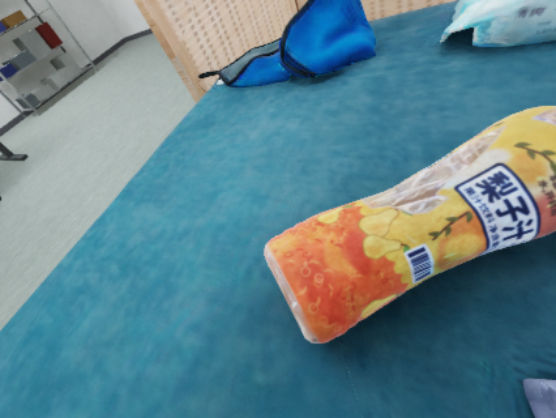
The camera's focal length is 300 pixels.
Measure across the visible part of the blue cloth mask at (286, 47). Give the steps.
True span: about 29.9 cm
Edges: (198, 77), (366, 20)
Span in pixels = sqrt((366 - 198)^2 + (77 - 20)^2) = 177 px
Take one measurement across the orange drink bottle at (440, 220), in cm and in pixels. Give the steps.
True span: about 5.4 cm
Edges: (417, 172), (461, 262)
Span in pixels = sqrt((461 - 417)^2 + (262 - 172)^2) = 100 px
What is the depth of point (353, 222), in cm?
15.7
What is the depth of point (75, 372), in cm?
23.7
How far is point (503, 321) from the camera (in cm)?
15.8
